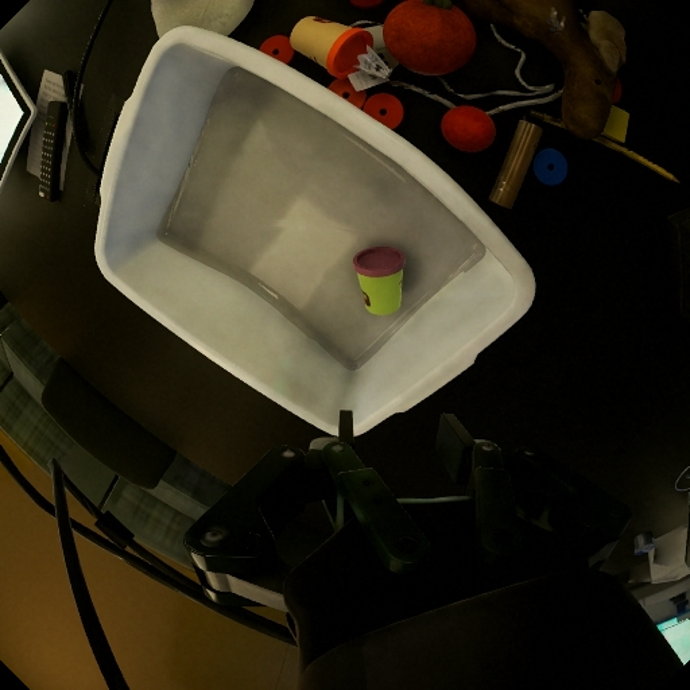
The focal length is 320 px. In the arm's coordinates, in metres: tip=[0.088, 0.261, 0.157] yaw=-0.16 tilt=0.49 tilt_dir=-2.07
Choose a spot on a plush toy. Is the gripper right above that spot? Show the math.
Plush toy: pixel (430, 51)
Where the gripper would land: (410, 272)
Offset right in the picture ≈ -0.005 m (measured in the arm's xy plane; from this camera angle, the point appears right of the landing spot)
Offset up in the picture ≈ 0.205 m
Picture right, in the arm's axes = (cos(yaw), sin(yaw)) = (cos(-0.16), sin(-0.16)) = (0.987, -0.159)
Picture up, in the arm's axes = (-sin(yaw), cos(yaw)) = (0.159, 0.987)
Move = offset right · picture right + offset up · picture up = -0.005 · (0.987, -0.159) + 0.205 · (0.159, 0.987) = (0.028, 0.203) m
New position = tip + move = (0.088, 0.261) + (0.028, 0.203) = (0.116, 0.464) m
Distance to move = √(0.028² + 0.203²) = 0.205 m
Lined up (within 0.02 m)? 0.205 ≥ 0.02, so no
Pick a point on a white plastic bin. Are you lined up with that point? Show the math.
White plastic bin: pixel (233, 200)
Where the gripper would land: (410, 272)
Offset right in the picture ≈ -0.193 m
Offset up in the picture ≈ 0.066 m
Picture right, in the arm's axes = (cos(yaw), sin(yaw)) = (cos(-0.16), sin(-0.16)) = (0.987, -0.159)
Picture up, in the arm's axes = (-sin(yaw), cos(yaw)) = (0.159, 0.987)
Move = offset right · picture right + offset up · picture up = -0.193 · (0.987, -0.159) + 0.066 · (0.159, 0.987) = (-0.180, 0.096) m
New position = tip + move = (0.088, 0.261) + (-0.180, 0.096) = (-0.092, 0.357) m
Distance to move = √((-0.180)² + 0.096²) = 0.204 m
Lined up (within 0.02 m)? 0.204 ≥ 0.02, so no
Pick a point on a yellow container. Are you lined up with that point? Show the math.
Yellow container: pixel (305, 34)
Where the gripper would land: (410, 272)
Offset right in the picture ≈ -0.102 m
Offset up in the picture ≈ 0.226 m
Picture right, in the arm's axes = (cos(yaw), sin(yaw)) = (cos(-0.16), sin(-0.16)) = (0.987, -0.159)
Picture up, in the arm's axes = (-sin(yaw), cos(yaw)) = (0.159, 0.987)
Move = offset right · picture right + offset up · picture up = -0.102 · (0.987, -0.159) + 0.226 · (0.159, 0.987) = (-0.065, 0.239) m
New position = tip + move = (0.088, 0.261) + (-0.065, 0.239) = (0.023, 0.500) m
Distance to move = √((-0.065)² + 0.239²) = 0.248 m
Lined up (within 0.02 m)? 0.248 ≥ 0.02, so no
